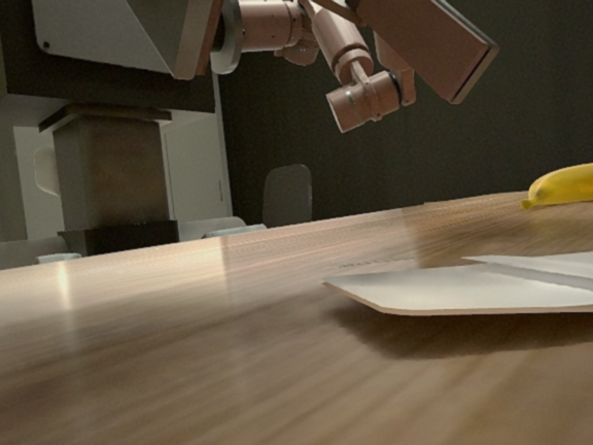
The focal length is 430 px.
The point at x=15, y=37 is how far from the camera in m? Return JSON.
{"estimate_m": 0.499}
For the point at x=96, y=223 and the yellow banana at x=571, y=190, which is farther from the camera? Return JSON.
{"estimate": "point at x=96, y=223"}
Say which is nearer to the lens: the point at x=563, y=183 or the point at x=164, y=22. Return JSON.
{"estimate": "point at x=164, y=22"}
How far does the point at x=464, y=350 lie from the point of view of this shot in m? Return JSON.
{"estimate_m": 0.074}
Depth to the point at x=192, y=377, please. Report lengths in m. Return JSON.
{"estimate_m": 0.074}
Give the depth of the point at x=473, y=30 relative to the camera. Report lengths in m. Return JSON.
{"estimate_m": 0.130}
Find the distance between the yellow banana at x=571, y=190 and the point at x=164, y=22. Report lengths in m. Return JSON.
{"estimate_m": 0.435}
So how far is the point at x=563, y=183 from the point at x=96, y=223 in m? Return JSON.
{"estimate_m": 0.558}
